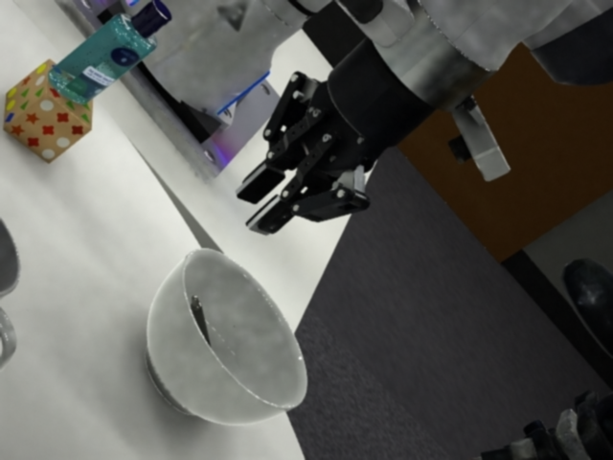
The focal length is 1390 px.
What is the distance between the camera and the wooden cube seen at x=30, y=104? Give it in centimetres. A rough figure will do. Answer in JSON.
Answer: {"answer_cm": 117}
Between the teal bottle seen at x=124, y=52 and the wooden cube seen at x=30, y=104, how far is it? Give it in centimetres. A rough figure will do. Answer in JSON.
Answer: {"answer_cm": 9}
What's the depth to the teal bottle seen at x=124, y=52? Give it in centimetres. A rough figure will do. Answer in JSON.
Answer: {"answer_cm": 116}
